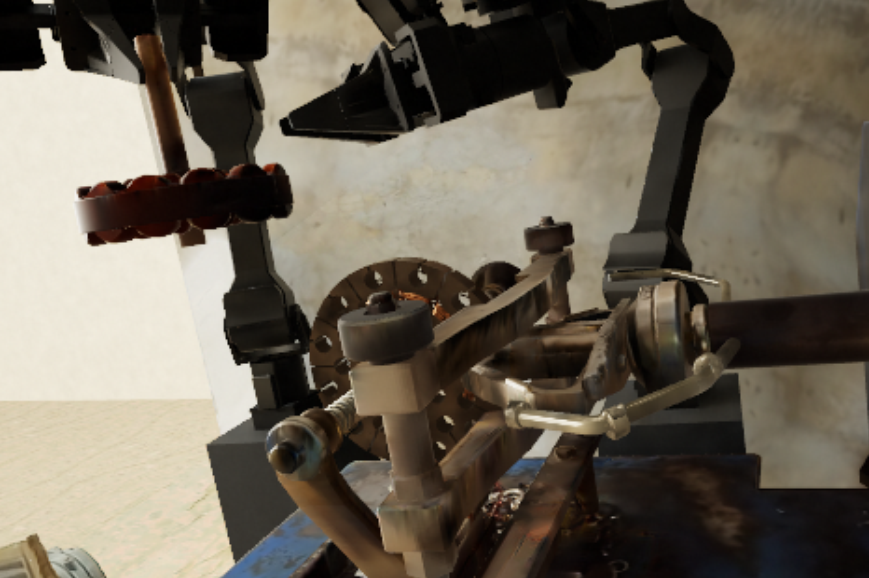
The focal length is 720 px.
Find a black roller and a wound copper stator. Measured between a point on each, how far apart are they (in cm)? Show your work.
Black roller: pixel (413, 330), depth ≈ 26.3 cm
Wound copper stator: pixel (155, 215), depth ≈ 41.6 cm
Gap across the image ≈ 18.0 cm
Depth gap = 41.6 − 26.3 = 15.3 cm
Distance = √(gap across the image² + depth gap²) = √(18.0² + 15.3²) = 23.6 cm
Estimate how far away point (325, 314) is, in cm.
41.8
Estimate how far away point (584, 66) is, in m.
0.59
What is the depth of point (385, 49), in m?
0.46
